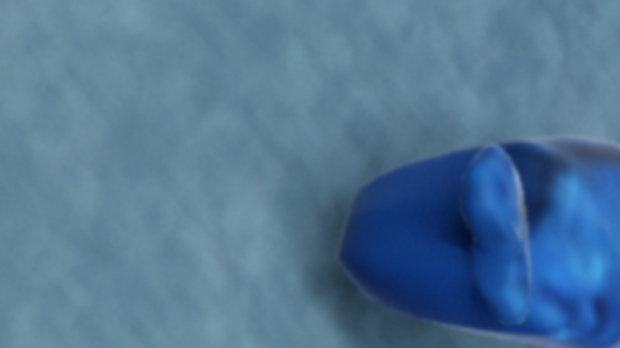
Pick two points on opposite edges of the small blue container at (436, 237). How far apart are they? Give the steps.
Actual size ≈ 4.6 cm
Opposite edges: (501, 142), (501, 338)
Size in pixels = 338 − 142 = 196 px
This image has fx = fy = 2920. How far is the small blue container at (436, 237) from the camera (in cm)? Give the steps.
Depth = focal length × actual size ÷ size in pixels = 2920 × 4.6 ÷ 196 = 68.5 cm
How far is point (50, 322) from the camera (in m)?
0.642
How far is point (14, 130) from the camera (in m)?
0.645
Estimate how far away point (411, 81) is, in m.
0.729
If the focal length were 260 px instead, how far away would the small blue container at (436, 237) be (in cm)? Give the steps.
Depth = focal length × actual size ÷ size in pixels = 260 × 4.6 ÷ 196 = 6.1 cm
